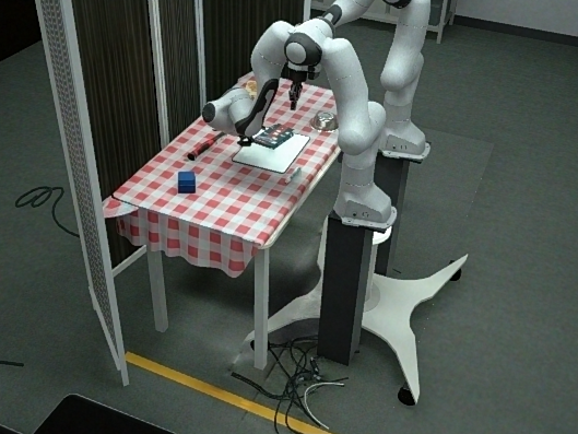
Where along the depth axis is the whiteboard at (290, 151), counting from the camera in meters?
2.8 m.
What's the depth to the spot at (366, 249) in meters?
2.6 m.
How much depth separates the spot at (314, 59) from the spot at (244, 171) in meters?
0.5 m.
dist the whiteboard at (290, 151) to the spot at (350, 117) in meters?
0.6 m.
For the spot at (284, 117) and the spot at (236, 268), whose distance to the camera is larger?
The spot at (284, 117).
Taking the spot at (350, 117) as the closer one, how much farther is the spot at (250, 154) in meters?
0.6 m.
